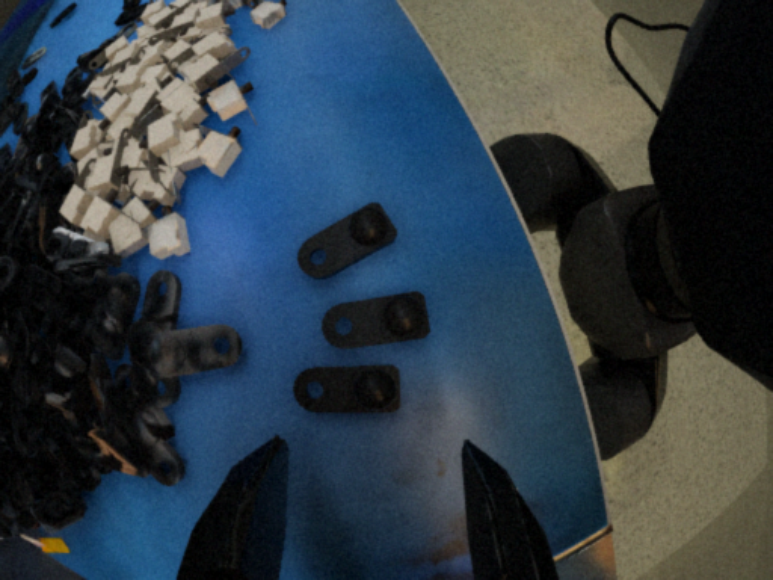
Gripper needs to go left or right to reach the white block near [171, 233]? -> Left.
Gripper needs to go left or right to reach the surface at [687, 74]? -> Right.
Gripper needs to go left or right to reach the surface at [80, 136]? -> Left.
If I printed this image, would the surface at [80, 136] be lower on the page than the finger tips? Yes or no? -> No.
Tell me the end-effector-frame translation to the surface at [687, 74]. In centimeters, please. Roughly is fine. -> Right by 13 cm, up by 14 cm, forward by 4 cm.
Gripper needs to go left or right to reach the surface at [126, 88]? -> Left.
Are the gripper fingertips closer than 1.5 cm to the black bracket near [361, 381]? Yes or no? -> No.
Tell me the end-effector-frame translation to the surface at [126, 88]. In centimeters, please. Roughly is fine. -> Left by 16 cm, up by 14 cm, forward by 11 cm.
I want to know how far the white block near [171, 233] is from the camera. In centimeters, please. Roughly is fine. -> 14 cm.
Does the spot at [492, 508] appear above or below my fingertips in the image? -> Below.
